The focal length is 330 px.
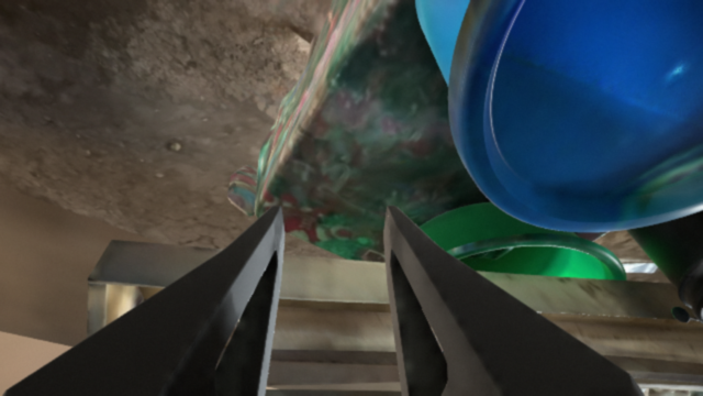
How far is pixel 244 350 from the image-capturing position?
89 mm

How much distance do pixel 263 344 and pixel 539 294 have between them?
1.253ft

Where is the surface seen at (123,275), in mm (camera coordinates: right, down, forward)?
(-219, 74, 320)

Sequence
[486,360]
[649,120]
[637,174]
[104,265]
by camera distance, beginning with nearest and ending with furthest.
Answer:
1. [486,360]
2. [649,120]
3. [637,174]
4. [104,265]

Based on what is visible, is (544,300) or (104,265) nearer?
(104,265)

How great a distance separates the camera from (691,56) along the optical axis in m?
0.14

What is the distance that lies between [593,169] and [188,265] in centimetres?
34.5

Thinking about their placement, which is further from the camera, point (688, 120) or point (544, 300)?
point (544, 300)

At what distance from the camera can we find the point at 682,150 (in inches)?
6.51

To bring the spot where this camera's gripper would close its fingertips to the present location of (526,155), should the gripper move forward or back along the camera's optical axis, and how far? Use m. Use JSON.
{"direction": "forward", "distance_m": 0.052}

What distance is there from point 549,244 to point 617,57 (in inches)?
10.98

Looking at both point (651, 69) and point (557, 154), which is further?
point (557, 154)

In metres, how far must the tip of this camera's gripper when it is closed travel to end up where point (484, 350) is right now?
0.07

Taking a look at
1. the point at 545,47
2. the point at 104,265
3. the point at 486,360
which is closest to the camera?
the point at 486,360

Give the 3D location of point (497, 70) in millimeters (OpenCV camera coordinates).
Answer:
(60, -52, 137)

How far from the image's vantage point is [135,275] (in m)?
0.32

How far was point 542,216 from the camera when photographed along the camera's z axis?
17.7cm

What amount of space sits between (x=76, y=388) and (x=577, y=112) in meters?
0.18

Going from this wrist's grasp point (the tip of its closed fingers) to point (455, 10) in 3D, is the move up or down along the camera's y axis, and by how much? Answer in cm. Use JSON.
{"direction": "up", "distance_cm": 10.2}

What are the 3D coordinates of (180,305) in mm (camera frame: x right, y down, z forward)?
(-29, 18, 56)

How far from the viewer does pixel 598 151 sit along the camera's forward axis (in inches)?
6.49

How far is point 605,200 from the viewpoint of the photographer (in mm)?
186

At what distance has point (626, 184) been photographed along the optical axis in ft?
0.59

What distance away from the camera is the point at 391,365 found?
343 mm

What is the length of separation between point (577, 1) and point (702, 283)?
0.29m

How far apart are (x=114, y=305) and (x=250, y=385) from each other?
33.8 cm

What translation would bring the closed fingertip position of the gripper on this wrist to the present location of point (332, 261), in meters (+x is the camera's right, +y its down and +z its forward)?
(-0.016, 0.063, 0.256)
